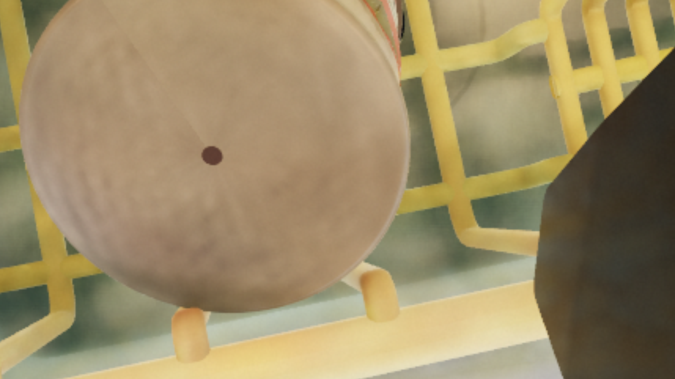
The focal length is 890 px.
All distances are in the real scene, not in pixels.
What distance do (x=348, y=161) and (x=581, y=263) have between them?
0.039 m

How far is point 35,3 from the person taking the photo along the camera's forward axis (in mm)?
172

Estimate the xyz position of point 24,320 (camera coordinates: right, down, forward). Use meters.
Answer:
(-0.058, 0.024, 0.165)

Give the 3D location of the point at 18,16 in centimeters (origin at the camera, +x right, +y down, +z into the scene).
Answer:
(-5.9, -3.2, 16.3)

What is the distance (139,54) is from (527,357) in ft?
0.211

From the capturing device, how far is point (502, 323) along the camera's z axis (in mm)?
113

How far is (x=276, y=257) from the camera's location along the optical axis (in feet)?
0.363

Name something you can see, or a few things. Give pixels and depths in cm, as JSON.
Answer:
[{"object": "yellow dish rack", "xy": [501, 321], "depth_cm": 11.3}]

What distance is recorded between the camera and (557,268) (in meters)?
0.079

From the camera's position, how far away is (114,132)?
0.341ft

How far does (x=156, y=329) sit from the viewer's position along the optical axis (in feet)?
0.543

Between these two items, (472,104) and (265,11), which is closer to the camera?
(265,11)

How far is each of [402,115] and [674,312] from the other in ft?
0.171

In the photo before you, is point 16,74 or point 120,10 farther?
point 16,74

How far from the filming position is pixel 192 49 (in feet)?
0.324

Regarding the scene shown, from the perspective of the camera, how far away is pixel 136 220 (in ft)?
0.358

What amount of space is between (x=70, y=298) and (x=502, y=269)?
0.079 meters

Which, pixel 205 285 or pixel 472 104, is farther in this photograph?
pixel 472 104
